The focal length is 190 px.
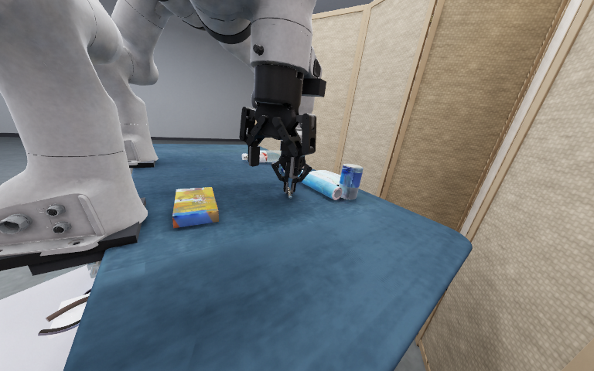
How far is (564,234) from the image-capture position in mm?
427

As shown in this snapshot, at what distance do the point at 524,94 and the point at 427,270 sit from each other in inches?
44.14

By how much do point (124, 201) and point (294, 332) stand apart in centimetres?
36.8

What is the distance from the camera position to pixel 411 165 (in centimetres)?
108.9

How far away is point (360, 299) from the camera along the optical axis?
277mm

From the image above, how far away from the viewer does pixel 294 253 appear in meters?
0.354

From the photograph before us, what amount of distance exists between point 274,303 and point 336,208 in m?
0.357

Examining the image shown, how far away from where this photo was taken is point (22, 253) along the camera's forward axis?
0.872 ft

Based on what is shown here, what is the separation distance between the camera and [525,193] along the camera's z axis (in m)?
0.539

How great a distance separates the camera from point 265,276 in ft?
0.976

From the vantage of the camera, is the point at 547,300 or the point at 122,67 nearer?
the point at 547,300

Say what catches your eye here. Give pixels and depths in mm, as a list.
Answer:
- light blue tube (328,187): 621 mm

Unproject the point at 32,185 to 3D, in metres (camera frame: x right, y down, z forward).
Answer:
(-0.382, -0.001, 0.270)

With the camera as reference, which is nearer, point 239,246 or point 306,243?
point 239,246

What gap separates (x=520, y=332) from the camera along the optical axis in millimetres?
477

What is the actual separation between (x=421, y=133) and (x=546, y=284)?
31.20 inches

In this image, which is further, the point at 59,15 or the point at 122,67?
the point at 122,67

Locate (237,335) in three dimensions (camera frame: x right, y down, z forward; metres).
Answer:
(-0.068, 0.173, 0.214)
